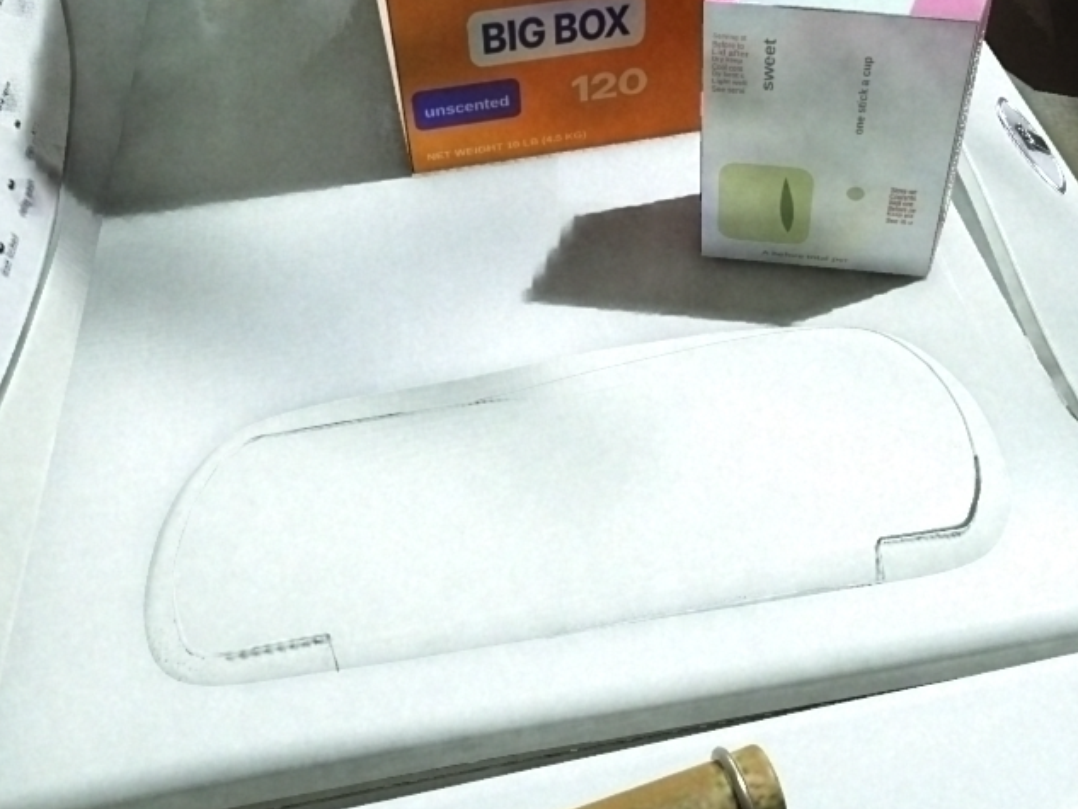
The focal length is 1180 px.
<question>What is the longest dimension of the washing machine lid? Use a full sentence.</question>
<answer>The longest side of the washing machine lid is approximately 33.2 cm.</answer>
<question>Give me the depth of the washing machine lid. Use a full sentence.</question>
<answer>The distance between the camera and the washing machine lid comes out to 44.3 cm.</answer>
